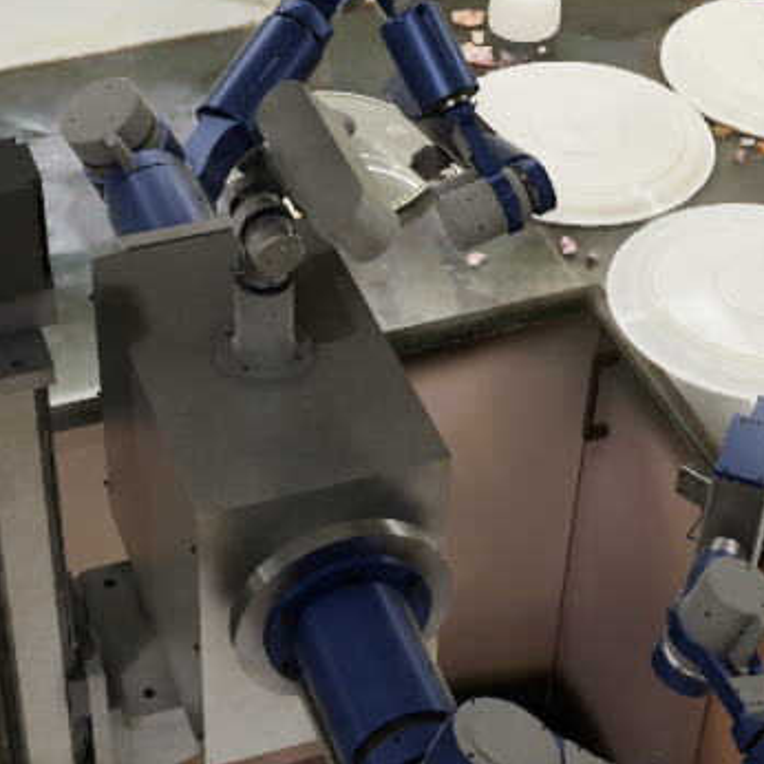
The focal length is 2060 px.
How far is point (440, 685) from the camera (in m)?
1.305
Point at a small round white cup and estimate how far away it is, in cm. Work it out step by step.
Position in the image: (531, 5)
Edges: (490, 5), (560, 5)
Size in the image = 560 - 490 = 70 px
Physical size ≈ 8.1 cm
Depth = focal length · physical size / size in the image = 2060 · 8.1 / 70 = 238.4 cm
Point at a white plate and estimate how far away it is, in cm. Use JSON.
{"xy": [751, 316], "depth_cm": 201.1}
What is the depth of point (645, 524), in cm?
213.9
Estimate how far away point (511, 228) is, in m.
1.821
